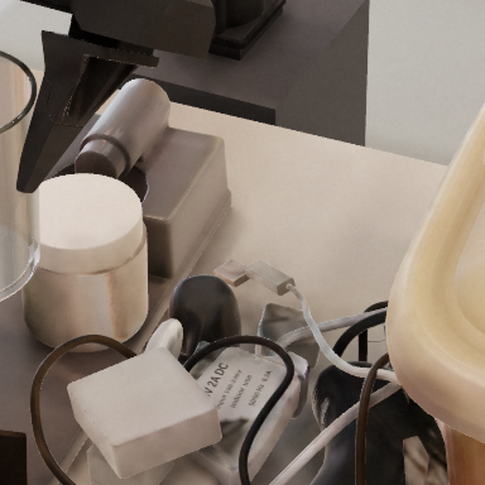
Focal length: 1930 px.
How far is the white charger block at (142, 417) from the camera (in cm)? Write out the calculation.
Actual size ≈ 5.1 cm
Edges: (119, 362), (166, 474)
Size in the image = √((166 − 119)² + (474 − 362)²) = 121 px
Distance = focal length × actual size / size in the image = 1930 × 5.1 / 121 = 81.3 cm
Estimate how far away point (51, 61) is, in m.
0.791
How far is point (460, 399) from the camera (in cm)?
62.8
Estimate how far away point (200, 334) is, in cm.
88.6
